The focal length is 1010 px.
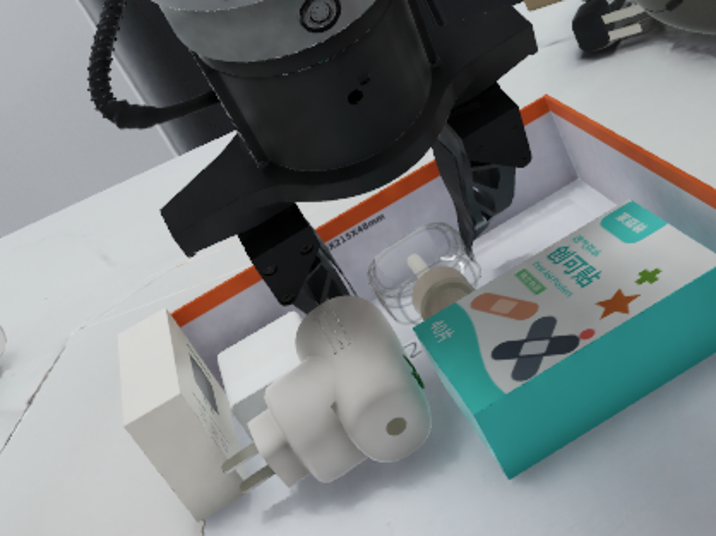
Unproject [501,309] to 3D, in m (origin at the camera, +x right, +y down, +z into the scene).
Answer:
(0.052, 0.015, 0.364)

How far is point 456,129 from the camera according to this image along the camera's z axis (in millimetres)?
371

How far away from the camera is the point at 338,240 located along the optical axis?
0.462 metres

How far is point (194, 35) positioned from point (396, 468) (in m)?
0.170

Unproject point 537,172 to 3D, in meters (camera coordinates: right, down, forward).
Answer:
(0.085, -0.045, 0.475)

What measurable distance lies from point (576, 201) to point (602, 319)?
14.4cm

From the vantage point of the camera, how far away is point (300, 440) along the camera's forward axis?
0.357 m

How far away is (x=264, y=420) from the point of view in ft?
1.228

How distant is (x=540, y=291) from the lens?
36.1 cm

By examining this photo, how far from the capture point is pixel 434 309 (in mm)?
410

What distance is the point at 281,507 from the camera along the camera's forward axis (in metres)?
0.383

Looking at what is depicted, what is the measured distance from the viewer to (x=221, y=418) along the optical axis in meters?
0.426

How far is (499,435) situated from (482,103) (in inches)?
4.91

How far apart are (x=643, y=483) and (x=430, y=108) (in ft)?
0.460

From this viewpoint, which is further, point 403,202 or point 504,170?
point 403,202

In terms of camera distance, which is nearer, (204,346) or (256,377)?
(256,377)

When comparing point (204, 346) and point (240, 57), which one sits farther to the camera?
point (204, 346)
